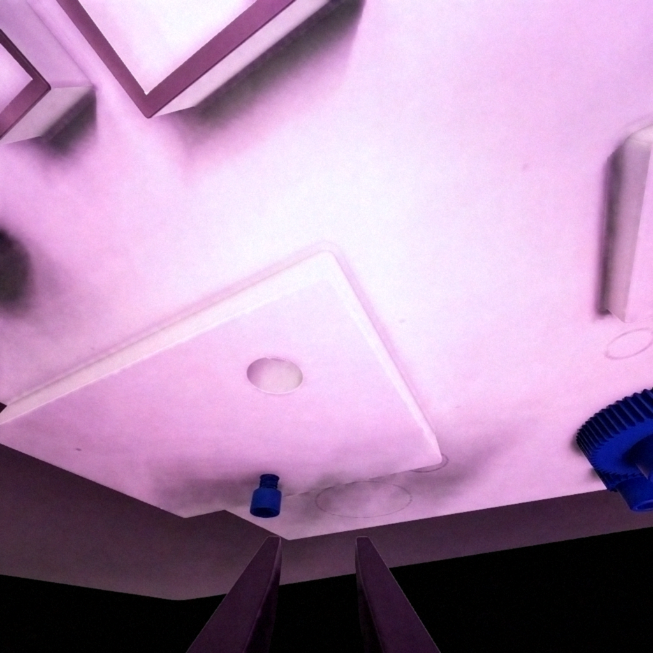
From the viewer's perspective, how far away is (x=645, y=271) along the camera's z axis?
7.3 centimetres

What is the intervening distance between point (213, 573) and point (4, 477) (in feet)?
0.910

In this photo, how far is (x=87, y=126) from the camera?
0.200ft

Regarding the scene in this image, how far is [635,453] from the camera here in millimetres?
125

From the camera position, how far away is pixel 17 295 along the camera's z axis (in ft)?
0.289

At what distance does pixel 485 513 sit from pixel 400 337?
20.8cm

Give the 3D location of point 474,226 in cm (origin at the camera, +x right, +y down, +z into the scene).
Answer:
(3.7, -2.5, 7.4)

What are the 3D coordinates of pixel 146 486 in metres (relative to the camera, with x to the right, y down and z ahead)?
(-0.087, 0.077, 0.144)

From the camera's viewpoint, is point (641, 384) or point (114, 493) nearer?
point (641, 384)

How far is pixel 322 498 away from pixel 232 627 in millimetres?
138

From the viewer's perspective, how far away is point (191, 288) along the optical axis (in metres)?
0.087

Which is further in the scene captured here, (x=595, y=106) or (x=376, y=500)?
(x=376, y=500)

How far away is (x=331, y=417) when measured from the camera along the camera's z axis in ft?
0.345

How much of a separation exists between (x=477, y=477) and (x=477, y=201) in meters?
0.160

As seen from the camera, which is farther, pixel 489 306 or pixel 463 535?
pixel 463 535

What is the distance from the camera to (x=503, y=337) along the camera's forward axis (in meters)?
0.099

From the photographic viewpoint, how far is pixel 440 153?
6.4cm
